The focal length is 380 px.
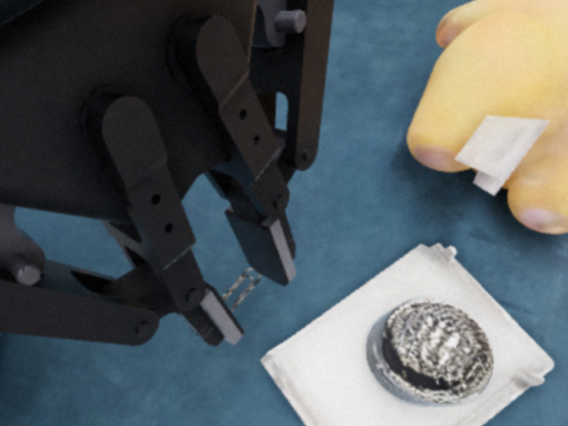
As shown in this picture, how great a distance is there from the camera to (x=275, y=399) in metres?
0.223

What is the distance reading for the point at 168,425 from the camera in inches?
8.11

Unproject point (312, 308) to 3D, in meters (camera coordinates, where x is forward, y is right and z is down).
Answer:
(0.254, 0.016, 0.066)

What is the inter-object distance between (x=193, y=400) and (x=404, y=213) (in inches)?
7.72

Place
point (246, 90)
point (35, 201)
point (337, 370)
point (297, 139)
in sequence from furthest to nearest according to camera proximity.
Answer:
point (337, 370), point (297, 139), point (246, 90), point (35, 201)

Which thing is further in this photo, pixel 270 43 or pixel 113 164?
pixel 270 43

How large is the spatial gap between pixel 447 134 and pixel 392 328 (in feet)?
0.391

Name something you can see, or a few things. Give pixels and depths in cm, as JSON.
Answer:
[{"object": "white flat rectangular slab", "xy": [328, 356], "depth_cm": 23.5}, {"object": "cylindrical container", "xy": [370, 346], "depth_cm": 22.7}]

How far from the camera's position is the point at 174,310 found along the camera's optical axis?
0.377ft

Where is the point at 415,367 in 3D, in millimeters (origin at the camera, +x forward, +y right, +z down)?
(209, 67, 84)

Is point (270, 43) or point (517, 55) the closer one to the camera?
point (270, 43)

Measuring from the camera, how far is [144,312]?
0.098 m

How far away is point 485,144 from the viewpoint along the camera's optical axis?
0.228m

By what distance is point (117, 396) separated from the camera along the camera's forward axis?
0.209 metres

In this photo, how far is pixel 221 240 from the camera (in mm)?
271

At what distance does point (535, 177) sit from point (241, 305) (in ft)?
0.606

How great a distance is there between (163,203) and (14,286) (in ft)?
0.124

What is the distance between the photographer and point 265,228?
0.135m
